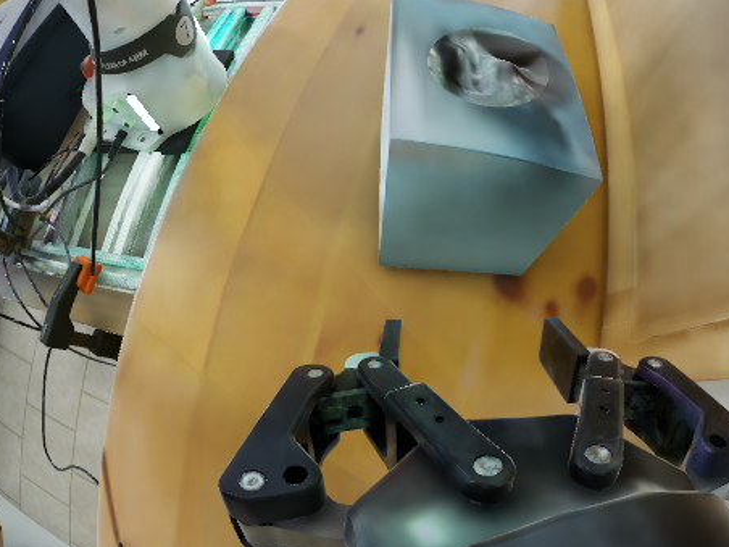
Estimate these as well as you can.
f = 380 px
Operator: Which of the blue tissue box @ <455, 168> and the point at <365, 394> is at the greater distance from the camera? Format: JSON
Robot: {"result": "blue tissue box @ <455, 168>"}
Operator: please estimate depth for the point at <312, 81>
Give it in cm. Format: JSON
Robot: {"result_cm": 34.3}
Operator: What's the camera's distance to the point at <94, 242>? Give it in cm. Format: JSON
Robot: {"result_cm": 33.2}
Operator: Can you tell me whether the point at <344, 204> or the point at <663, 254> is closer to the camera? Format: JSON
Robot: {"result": "point at <663, 254>"}
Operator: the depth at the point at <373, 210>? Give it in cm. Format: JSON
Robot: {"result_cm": 30.4}
